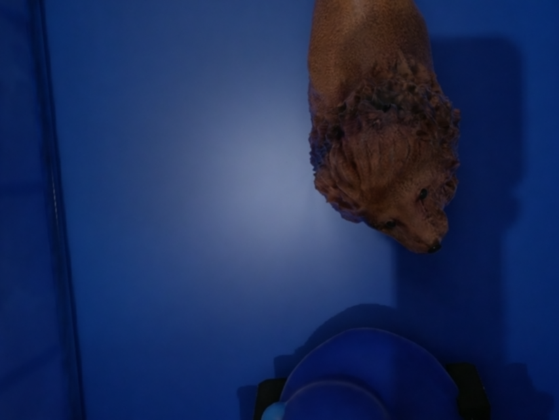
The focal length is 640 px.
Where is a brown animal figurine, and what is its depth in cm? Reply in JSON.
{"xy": [376, 109], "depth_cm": 12.2}
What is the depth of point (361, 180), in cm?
11.8
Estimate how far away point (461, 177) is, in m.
0.191
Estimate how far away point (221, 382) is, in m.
0.197
